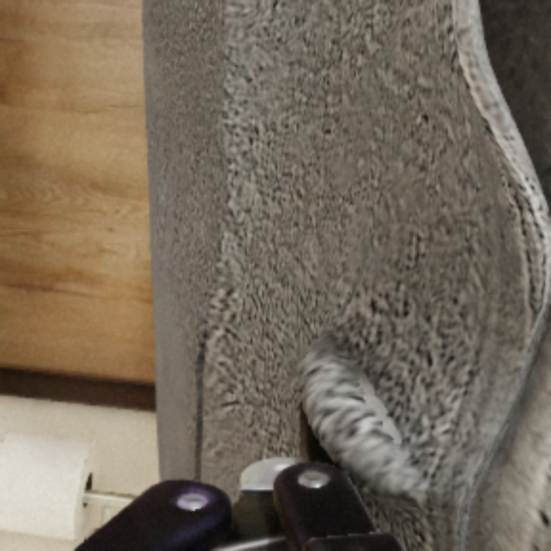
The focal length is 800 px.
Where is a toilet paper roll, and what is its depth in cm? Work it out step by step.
Pixel: (44, 488)
Edge pixels: (35, 535), (49, 434)
Apparent span = √((49 - 35)² + (535 - 434)²) = 102 px
Real span ≈ 11.6 cm
Depth = focal length · real span / apparent span = 800 · 11.6 / 102 = 91.0 cm
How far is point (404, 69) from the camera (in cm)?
13.8
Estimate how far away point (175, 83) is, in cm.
28.1
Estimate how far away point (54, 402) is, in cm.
135.1
